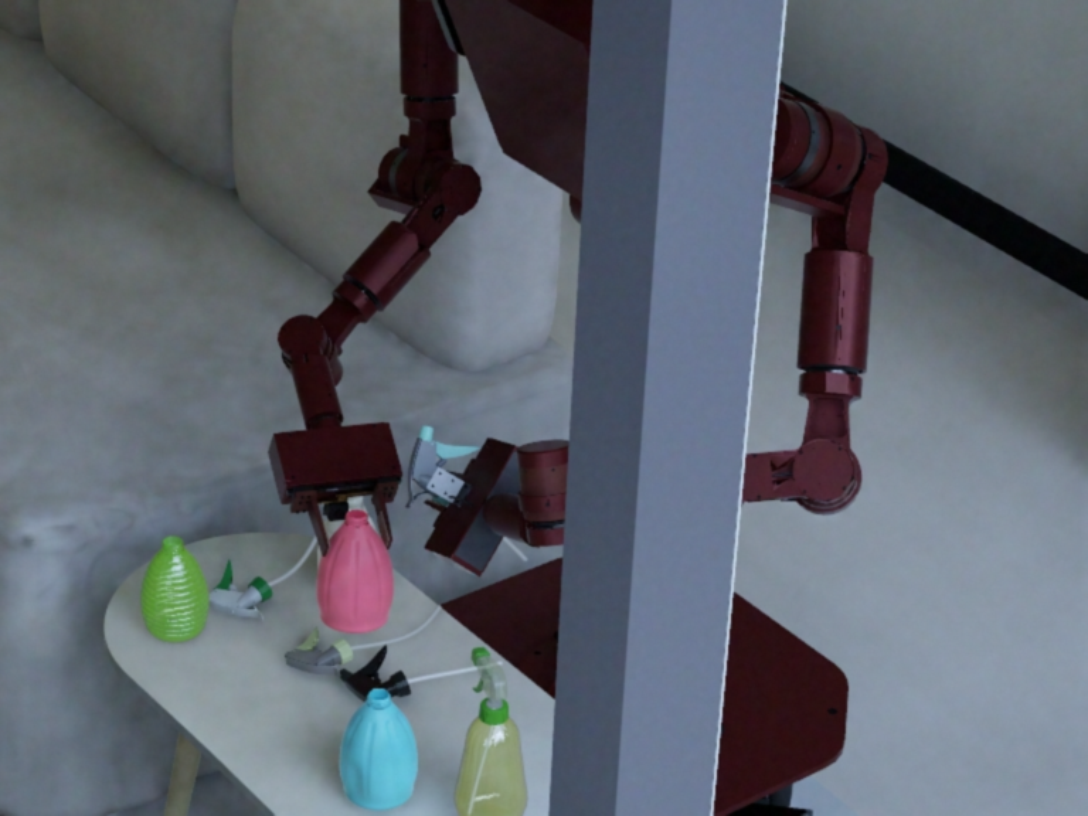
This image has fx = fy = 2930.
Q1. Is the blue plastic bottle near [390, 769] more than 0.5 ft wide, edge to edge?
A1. No

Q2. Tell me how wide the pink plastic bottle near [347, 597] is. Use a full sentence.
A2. The true width of the pink plastic bottle near [347, 597] is 0.3 ft.

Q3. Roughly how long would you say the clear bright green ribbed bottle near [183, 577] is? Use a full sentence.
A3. The span of the clear bright green ribbed bottle near [183, 577] along its longest direction is 0.4 ft.

